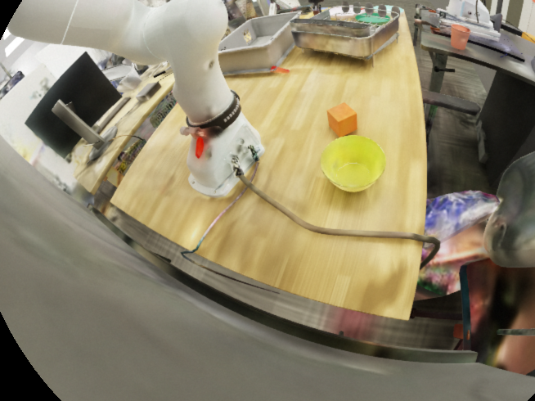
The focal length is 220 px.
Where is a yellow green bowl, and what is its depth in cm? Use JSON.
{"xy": [362, 163], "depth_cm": 45.4}
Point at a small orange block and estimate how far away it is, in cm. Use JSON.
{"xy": [342, 115], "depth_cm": 47.5}
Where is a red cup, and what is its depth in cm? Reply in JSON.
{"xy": [457, 40], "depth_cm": 54.3}
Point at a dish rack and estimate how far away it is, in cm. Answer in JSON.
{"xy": [330, 44], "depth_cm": 62.9}
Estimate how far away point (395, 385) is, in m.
0.192
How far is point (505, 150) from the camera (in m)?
0.817
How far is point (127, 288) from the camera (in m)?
0.245
